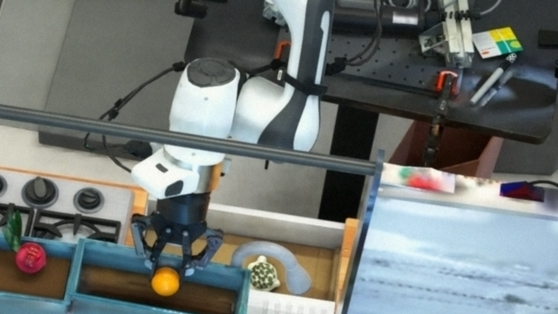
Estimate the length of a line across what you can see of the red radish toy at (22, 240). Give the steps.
Physical span: about 9.3 cm
Edges: (9, 214), (37, 270)
Span in pixels = sqrt((37 - 9)^2 + (270 - 214)^2) = 63 px
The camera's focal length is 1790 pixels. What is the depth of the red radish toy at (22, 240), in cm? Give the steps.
Distance from the camera = focal length * physical span / span in pixels = 1790 * 9.3 / 63 = 264.2 cm
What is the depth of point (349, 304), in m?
2.66
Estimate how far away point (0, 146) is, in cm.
367.9
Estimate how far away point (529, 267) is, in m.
2.50
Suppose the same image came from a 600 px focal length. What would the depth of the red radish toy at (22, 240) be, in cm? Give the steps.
Distance from the camera = focal length * physical span / span in pixels = 600 * 9.3 / 63 = 88.6 cm
